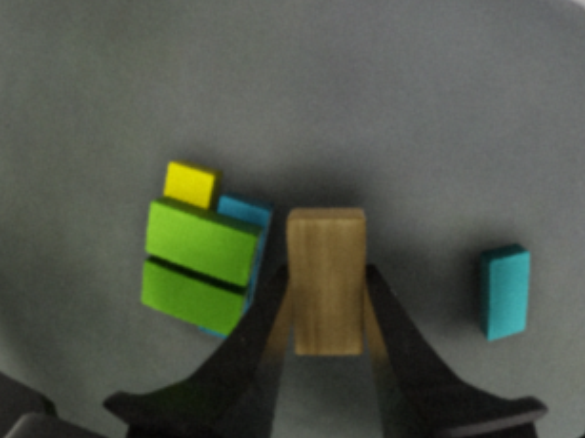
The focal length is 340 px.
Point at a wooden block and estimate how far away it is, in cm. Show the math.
Position in the image: (340, 318)
Endpoints: (289, 280), (365, 280)
Size in pixels = 365 - 289 = 76 px
Real size ≈ 2.6 cm
Distance from the camera = focal length × real size / size in pixels = 340 × 2.6 / 76 = 11.6 cm
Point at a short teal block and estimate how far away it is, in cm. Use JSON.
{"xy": [511, 301], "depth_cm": 17.1}
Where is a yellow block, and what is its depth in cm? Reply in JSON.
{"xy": [191, 174], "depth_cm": 16.0}
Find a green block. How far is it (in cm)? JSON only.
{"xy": [216, 252], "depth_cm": 15.0}
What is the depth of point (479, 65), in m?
0.167
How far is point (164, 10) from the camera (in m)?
0.162
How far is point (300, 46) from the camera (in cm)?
16.6
